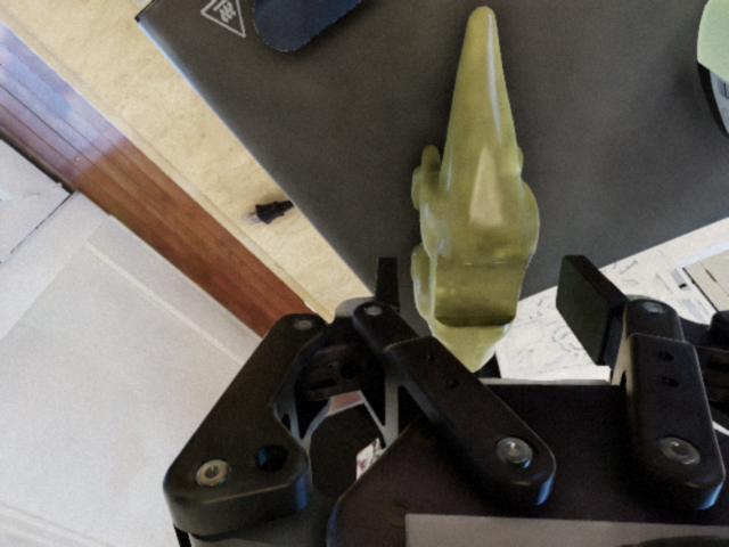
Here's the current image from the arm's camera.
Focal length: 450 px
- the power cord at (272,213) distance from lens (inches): 17.2
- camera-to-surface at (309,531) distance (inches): 2.9
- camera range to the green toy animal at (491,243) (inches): 6.0
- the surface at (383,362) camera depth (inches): 4.1
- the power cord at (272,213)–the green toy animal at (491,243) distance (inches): 12.5
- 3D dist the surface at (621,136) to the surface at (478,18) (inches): 3.2
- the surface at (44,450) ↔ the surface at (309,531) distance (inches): 53.3
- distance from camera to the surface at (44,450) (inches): 43.8
